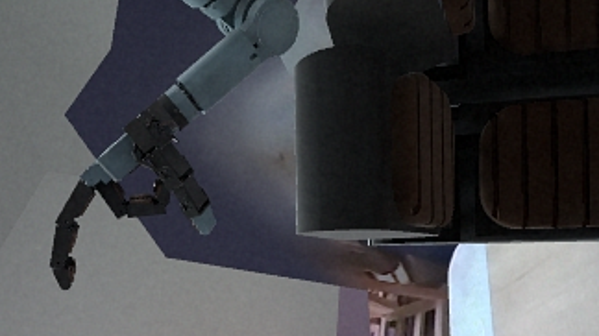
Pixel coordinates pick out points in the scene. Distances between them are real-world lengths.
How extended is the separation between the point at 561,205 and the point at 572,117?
12 millimetres

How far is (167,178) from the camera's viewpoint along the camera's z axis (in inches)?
16.70

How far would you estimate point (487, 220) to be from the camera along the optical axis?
64 mm

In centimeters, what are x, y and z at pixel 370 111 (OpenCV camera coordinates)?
(0.7, -0.5, 4.8)

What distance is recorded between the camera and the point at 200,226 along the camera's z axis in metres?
0.447

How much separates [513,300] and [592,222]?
314 mm

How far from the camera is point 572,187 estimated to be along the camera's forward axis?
0.061m

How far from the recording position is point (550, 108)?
0.064 m

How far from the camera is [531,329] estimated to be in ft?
0.973

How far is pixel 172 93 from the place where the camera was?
1.609 ft

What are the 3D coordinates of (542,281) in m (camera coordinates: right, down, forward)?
(0.170, 0.086, 0.301)

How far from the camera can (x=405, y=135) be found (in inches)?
1.91

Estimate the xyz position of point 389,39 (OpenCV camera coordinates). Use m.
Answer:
(0.010, -0.014, 0.057)

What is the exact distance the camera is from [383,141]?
1.89 inches

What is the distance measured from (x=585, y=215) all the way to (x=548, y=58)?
0.022 metres

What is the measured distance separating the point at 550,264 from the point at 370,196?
31.1cm
